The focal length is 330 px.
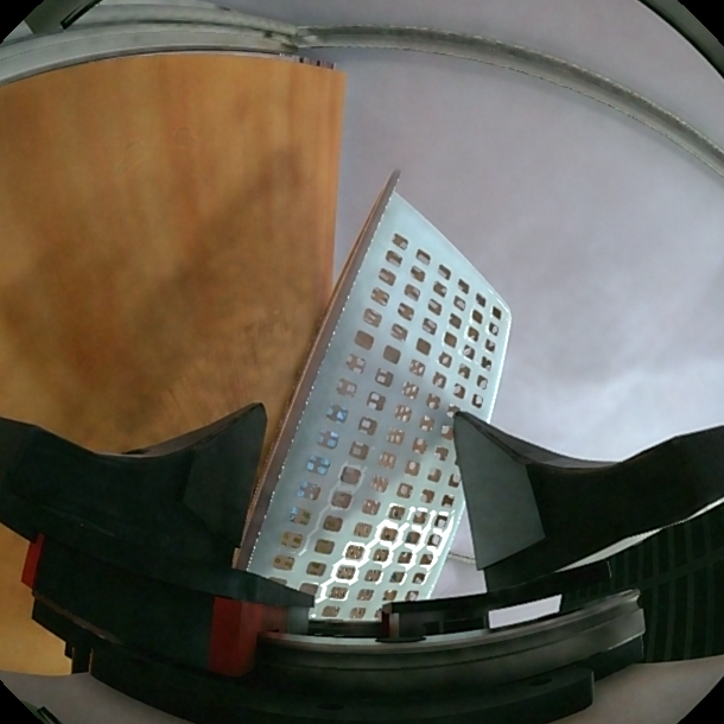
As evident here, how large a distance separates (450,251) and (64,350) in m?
0.184

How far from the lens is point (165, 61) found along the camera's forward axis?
0.259 ft

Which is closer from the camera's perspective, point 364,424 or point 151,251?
point 151,251

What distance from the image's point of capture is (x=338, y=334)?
12.8 cm

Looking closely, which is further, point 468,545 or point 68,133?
point 468,545

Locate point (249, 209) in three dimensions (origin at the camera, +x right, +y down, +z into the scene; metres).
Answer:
(-0.071, -0.096, 0.186)

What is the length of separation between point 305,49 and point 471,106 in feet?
0.554

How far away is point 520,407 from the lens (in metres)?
0.461

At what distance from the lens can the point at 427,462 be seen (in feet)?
0.466

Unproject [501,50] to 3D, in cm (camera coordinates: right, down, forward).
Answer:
(11.3, -25.1, 16.6)

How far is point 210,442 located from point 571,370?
439 mm

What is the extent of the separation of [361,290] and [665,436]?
1.939 ft

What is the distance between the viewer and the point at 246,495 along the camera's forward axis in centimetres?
11.9

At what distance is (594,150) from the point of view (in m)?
0.205

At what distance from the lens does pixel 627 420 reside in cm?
39.8

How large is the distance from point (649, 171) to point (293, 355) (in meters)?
0.410

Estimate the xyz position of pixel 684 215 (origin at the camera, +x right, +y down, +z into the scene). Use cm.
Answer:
(32.6, -14.8, 19.7)

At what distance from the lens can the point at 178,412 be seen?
7.04 inches

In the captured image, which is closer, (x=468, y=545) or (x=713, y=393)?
(x=713, y=393)

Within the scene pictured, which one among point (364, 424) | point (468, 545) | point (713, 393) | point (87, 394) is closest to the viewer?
point (87, 394)

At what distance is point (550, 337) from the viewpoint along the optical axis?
366 mm

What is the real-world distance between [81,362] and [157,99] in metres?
0.115

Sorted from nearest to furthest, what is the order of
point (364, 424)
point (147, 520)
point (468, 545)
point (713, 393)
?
point (147, 520) < point (713, 393) < point (364, 424) < point (468, 545)
